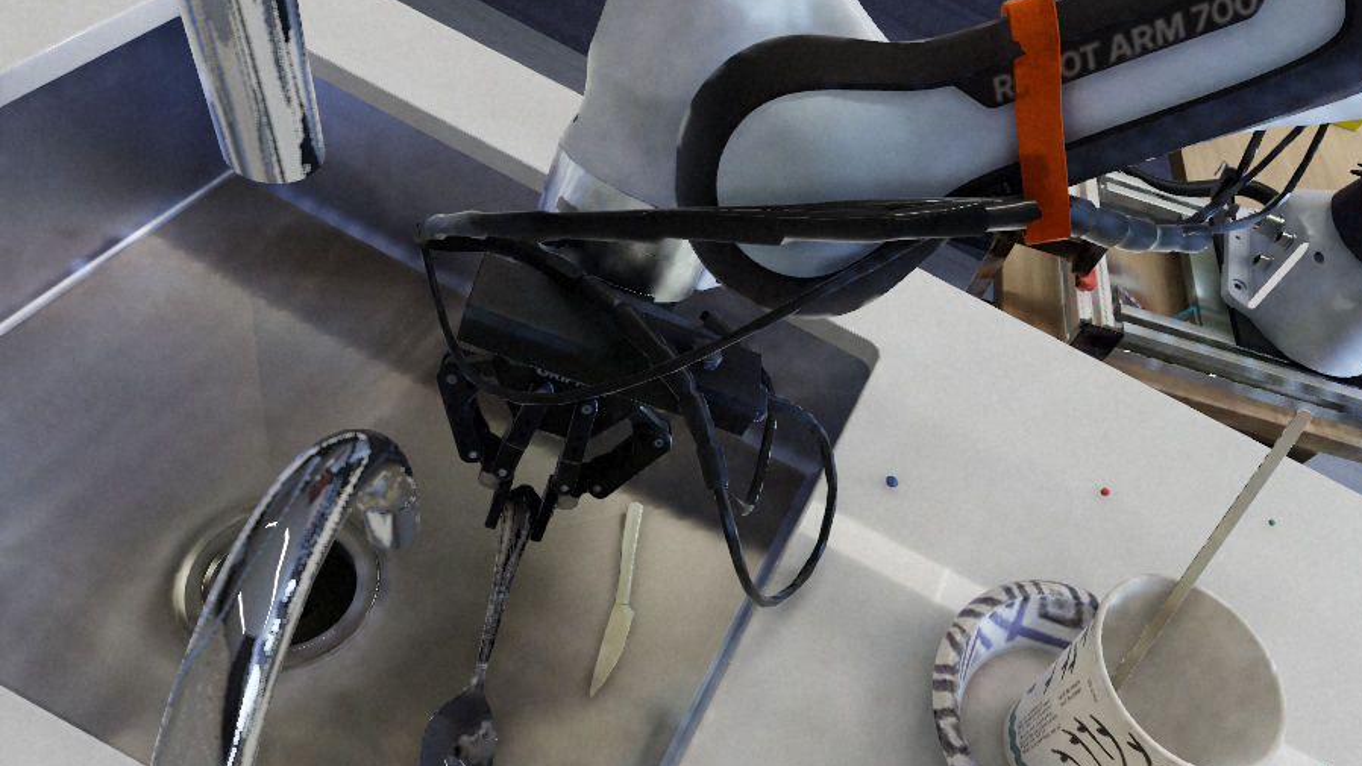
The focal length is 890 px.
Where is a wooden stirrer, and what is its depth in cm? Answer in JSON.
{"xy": [1279, 451], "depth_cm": 37.0}
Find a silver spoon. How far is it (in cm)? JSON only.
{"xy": [451, 762], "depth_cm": 50.8}
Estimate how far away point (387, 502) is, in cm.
26.5
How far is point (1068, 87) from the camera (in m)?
0.290
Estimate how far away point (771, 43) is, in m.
0.305
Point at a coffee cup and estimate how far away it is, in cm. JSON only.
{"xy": [1123, 745], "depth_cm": 36.5}
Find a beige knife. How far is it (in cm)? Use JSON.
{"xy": [615, 630], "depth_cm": 60.1}
